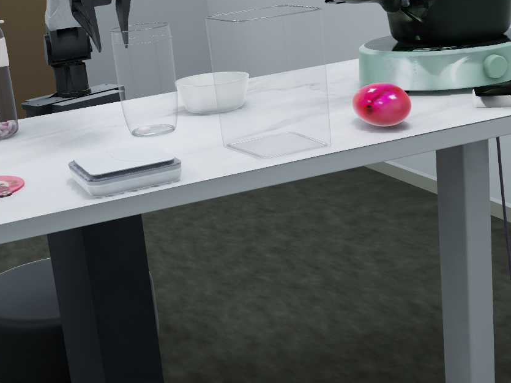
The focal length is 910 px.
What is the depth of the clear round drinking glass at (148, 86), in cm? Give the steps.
Physical size ≈ 17.2 cm
Edge pixels: (139, 23), (156, 135)
Apparent size = √((156 − 139)² + (135 − 23)²) = 113 px
Depth = focal length × physical size ÷ apparent size = 910 × 17.2 ÷ 113 = 138.5 cm
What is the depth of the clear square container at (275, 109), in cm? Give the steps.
Physical size ≈ 14.5 cm
Edge pixels: (215, 90), (326, 75)
Apparent size = √((326 − 215)² + (90 − 75)²) = 112 px
Depth = focal length × physical size ÷ apparent size = 910 × 14.5 ÷ 112 = 117.8 cm
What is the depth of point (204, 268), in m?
2.791
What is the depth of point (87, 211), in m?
1.025
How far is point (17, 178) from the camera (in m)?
1.153
